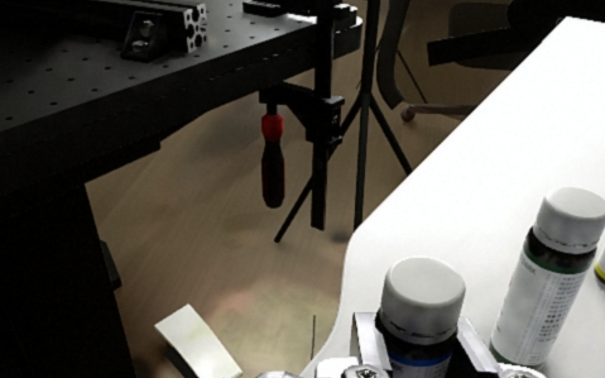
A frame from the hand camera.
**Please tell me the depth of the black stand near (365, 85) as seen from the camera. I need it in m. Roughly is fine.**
1.06 m

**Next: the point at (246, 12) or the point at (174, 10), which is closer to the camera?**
the point at (174, 10)

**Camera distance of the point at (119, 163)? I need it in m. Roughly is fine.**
0.41 m

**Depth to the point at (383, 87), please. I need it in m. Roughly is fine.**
1.54 m

